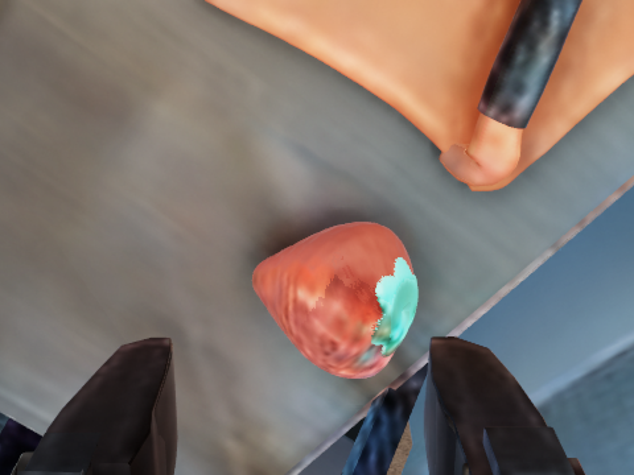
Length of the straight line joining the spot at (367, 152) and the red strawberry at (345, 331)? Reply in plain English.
The spot at (367, 152) and the red strawberry at (345, 331) are 0.050m apart.

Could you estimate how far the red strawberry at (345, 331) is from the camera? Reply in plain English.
From the viewpoint of this photo, the red strawberry at (345, 331) is 0.193m away.

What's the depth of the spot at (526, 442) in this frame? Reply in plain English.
Relative to the camera, the spot at (526, 442) sits at a depth of 0.128m.

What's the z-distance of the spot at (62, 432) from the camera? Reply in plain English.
The distance between the lens and the spot at (62, 432) is 0.133m.

